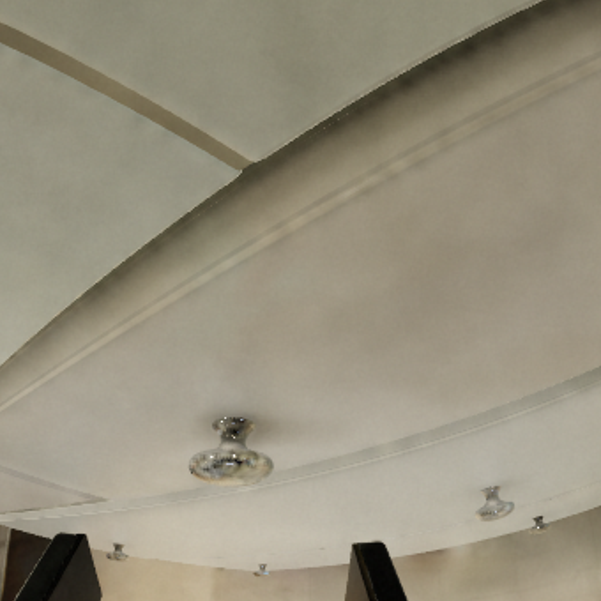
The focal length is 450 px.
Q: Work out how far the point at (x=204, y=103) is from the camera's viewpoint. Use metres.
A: Approx. 0.054 m
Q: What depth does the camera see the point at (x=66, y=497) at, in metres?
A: Approx. 0.291 m
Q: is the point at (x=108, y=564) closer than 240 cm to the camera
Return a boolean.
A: True
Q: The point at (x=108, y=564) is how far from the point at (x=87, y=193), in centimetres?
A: Approx. 164.2 cm
